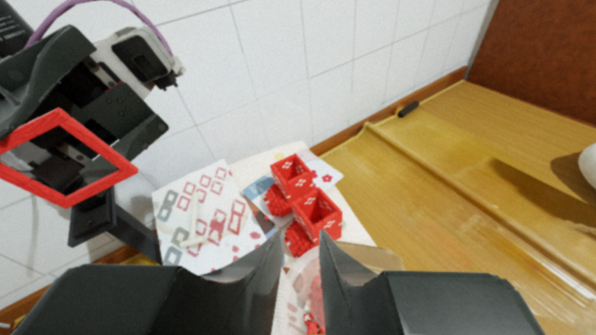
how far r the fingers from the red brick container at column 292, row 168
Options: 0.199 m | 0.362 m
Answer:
0.362 m
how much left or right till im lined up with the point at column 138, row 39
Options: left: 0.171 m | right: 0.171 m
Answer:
left: 0.171 m
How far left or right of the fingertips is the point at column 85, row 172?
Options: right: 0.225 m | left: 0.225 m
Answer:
left: 0.225 m
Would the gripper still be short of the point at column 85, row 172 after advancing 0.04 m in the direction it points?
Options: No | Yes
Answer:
Yes
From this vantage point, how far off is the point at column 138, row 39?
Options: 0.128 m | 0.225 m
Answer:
0.225 m
